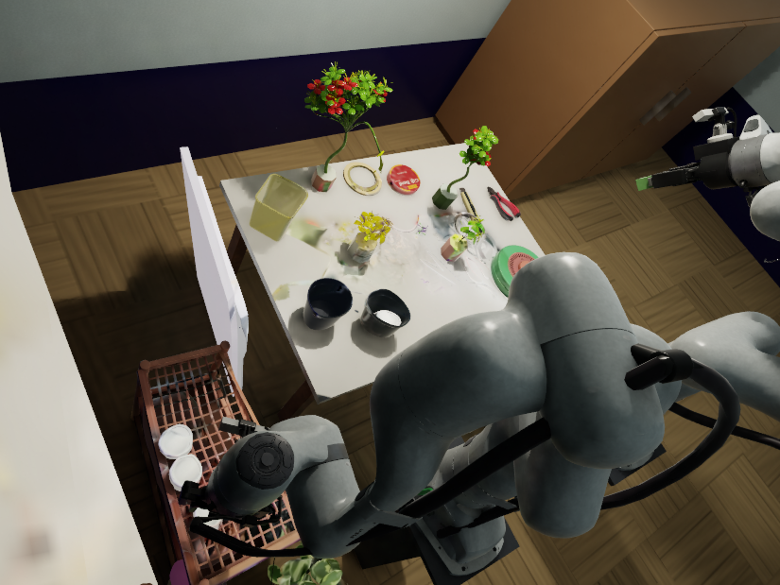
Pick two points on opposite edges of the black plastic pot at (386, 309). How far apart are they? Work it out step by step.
Real size: about 10.2 cm
Opposite edges: (363, 326), (401, 299)
Size in the image = sqrt((401 - 363)^2 + (326 - 299)^2) = 47 px
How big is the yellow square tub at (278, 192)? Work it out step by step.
Real size: about 13.5 cm
Opposite edges: (259, 232), (291, 180)
Size in the image = sqrt((291 - 259)^2 + (232 - 180)^2) = 61 px
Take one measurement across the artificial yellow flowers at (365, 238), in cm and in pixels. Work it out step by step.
Real size: about 11.6 cm
Opposite edges: (354, 259), (378, 215)
Size in the image = sqrt((378 - 354)^2 + (259 - 215)^2) = 50 px
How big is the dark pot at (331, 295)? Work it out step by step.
Real size: about 10.3 cm
Opposite edges: (328, 278), (328, 327)
Size in the image = 327 - 278 = 49 px
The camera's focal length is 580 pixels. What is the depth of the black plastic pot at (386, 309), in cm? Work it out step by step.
Distance = focal length * real size / size in the image = 580 * 10.2 / 47 = 125.9 cm
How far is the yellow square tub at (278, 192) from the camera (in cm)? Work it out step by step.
Distance = focal length * real size / size in the image = 580 * 13.5 / 61 = 128.4 cm
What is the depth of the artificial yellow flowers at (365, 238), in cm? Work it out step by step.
Distance = focal length * real size / size in the image = 580 * 11.6 / 50 = 134.6 cm
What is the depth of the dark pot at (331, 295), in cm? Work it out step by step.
Distance = focal length * real size / size in the image = 580 * 10.3 / 49 = 121.9 cm
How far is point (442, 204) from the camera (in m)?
1.50
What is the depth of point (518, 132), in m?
1.99
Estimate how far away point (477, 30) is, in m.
1.98
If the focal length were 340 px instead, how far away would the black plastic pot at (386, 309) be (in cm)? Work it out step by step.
Distance = focal length * real size / size in the image = 340 * 10.2 / 47 = 73.8 cm
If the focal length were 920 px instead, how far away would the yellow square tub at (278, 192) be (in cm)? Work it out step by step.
Distance = focal length * real size / size in the image = 920 * 13.5 / 61 = 203.6 cm
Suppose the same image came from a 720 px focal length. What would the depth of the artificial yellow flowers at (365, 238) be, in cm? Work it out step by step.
Distance = focal length * real size / size in the image = 720 * 11.6 / 50 = 167.0 cm
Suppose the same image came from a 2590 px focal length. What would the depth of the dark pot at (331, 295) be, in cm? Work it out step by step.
Distance = focal length * real size / size in the image = 2590 * 10.3 / 49 = 544.4 cm
